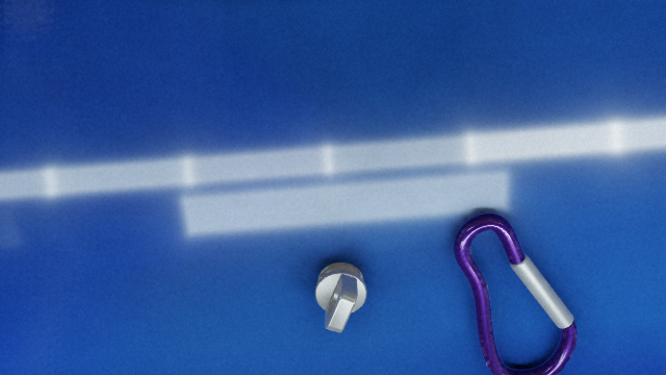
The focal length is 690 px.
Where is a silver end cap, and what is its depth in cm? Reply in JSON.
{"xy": [344, 284], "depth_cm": 14.2}
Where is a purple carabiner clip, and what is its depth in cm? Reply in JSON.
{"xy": [512, 249], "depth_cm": 14.5}
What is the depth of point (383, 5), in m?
0.13
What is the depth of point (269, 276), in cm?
15.2
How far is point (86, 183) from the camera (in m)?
0.14
